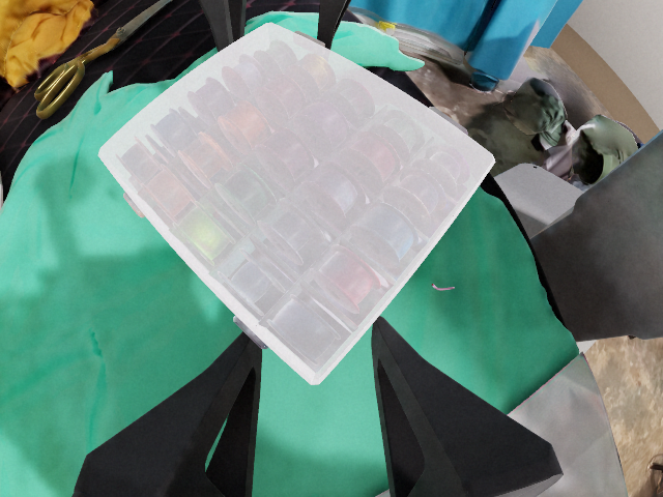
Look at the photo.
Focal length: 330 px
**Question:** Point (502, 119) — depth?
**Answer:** 119.5 centimeters

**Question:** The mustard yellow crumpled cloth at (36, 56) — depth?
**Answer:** 22.6 centimeters

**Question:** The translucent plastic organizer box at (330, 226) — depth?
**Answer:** 9.4 centimeters

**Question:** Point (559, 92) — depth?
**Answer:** 129.7 centimeters

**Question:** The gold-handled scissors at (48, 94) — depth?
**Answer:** 23.0 centimeters

